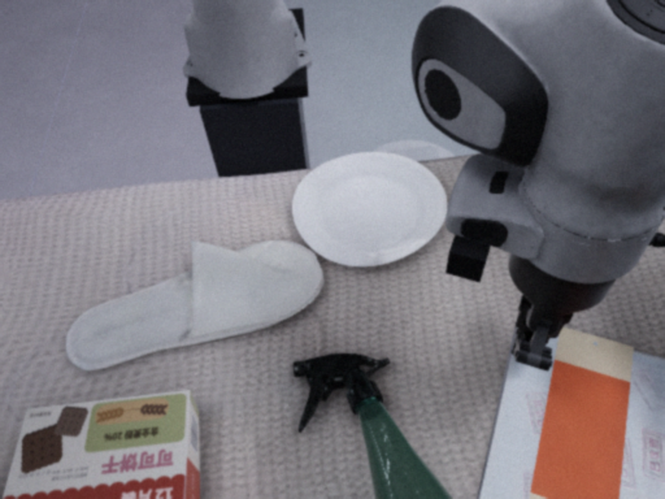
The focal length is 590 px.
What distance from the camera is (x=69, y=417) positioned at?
506 mm

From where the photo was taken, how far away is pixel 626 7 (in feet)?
0.87

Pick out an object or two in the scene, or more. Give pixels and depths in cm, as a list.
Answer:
- green spray bottle (407, 478): 44.7 cm
- white slipper (263, 270): 63.0 cm
- white plate (369, 192): 70.8 cm

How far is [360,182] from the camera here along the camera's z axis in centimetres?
71.9

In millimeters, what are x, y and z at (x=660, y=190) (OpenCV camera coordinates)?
(176, -32, 316)

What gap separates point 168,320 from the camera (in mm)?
611

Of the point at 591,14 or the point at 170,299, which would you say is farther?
the point at 170,299

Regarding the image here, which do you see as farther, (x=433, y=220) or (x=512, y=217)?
(x=433, y=220)

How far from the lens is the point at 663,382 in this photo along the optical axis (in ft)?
1.77

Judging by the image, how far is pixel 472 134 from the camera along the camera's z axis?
0.35 metres

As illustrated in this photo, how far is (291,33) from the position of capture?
80.4 cm

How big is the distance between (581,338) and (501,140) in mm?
312

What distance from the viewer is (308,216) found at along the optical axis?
67.9 cm

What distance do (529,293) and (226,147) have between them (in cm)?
58.2

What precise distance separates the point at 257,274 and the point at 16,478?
0.28 metres

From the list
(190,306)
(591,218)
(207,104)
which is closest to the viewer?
(591,218)

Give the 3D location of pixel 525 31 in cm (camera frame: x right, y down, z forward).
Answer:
(10.1, -11.4, 30.9)

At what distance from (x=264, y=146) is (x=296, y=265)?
311 mm
